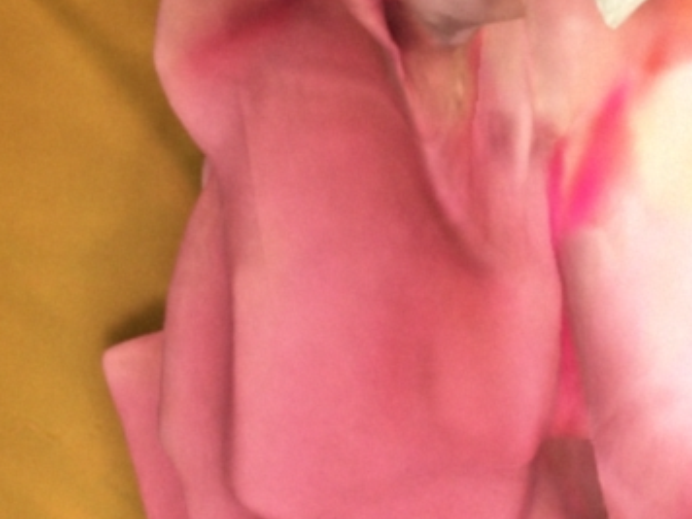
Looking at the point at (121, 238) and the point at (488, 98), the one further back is the point at (121, 238).
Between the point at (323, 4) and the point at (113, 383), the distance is 97 mm.
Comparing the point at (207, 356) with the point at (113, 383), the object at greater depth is the point at (113, 383).
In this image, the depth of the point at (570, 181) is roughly 267 mm.
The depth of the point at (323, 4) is 222 mm.
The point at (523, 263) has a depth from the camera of 224 mm.
